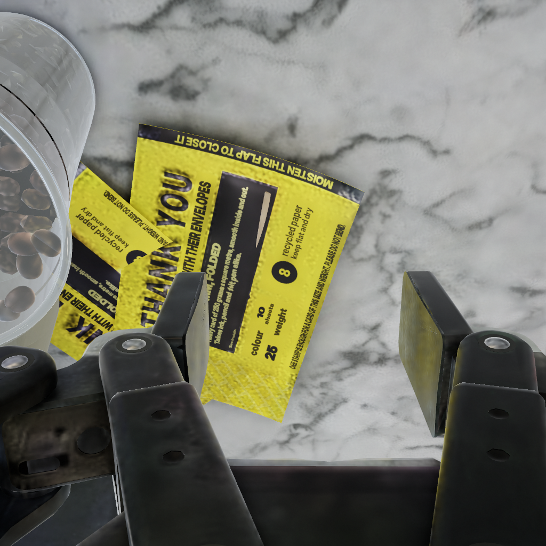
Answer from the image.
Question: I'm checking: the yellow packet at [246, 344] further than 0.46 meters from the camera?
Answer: no

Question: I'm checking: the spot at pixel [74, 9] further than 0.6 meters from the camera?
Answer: no

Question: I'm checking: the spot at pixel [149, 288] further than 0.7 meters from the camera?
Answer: no

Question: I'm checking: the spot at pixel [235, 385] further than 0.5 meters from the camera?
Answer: no

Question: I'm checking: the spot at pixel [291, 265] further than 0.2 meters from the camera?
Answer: yes

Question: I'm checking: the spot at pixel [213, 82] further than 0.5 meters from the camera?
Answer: no

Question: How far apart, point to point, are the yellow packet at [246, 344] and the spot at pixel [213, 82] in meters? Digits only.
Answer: 0.136

